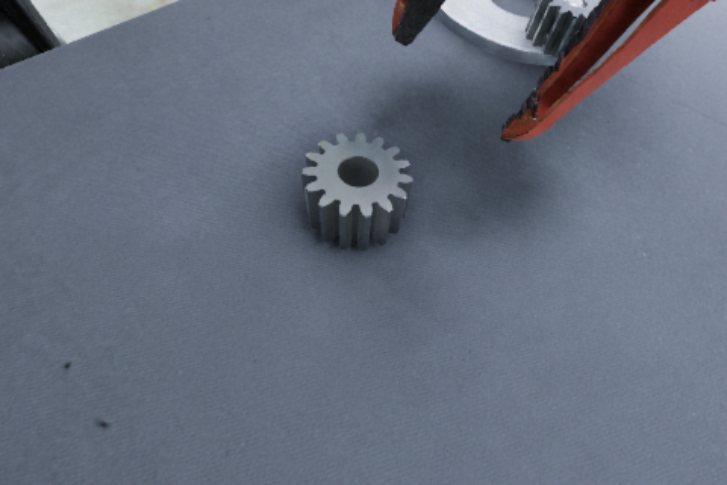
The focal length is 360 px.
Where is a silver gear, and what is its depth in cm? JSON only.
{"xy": [343, 187], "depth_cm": 13.2}
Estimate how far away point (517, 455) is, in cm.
11.6
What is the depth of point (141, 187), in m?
0.151
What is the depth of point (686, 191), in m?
0.192
